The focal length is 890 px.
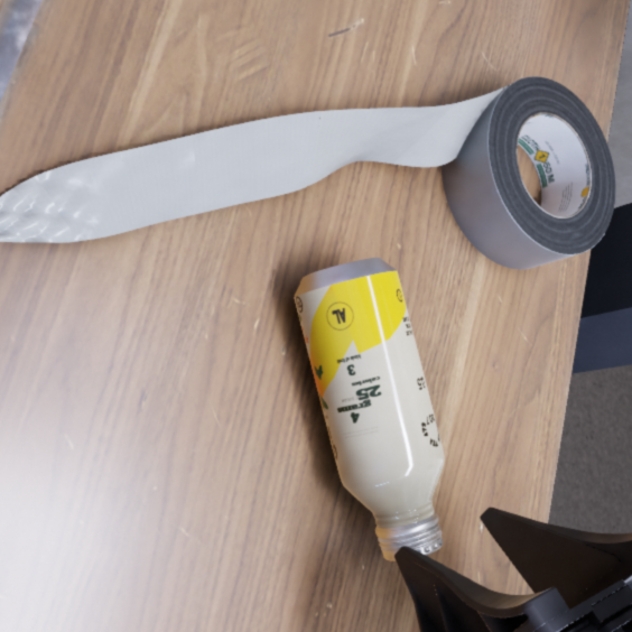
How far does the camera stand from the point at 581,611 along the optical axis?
39.9cm

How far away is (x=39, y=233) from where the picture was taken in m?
0.479

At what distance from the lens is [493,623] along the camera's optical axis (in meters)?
0.422

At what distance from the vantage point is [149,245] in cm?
51.9

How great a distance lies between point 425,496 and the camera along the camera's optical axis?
1.735 ft

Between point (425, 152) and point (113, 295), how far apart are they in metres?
0.251

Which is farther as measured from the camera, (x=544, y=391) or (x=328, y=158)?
(x=544, y=391)

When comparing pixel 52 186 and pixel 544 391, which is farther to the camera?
pixel 544 391

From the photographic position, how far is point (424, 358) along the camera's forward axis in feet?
2.034

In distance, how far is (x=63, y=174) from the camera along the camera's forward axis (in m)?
0.486

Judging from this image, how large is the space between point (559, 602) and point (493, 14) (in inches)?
19.57

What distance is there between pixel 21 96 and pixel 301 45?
7.97 inches

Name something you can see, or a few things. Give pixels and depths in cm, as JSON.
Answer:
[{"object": "gray duct tape", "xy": [475, 159], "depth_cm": 62.9}]

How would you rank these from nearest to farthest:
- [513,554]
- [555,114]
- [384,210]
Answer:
[513,554] < [384,210] < [555,114]

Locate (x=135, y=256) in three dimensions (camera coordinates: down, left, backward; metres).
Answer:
(-0.035, 0.104, -0.512)

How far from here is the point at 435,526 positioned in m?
0.534

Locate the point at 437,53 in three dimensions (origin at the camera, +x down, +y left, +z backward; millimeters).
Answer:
(-200, -93, -680)

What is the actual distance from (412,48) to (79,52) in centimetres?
26.3
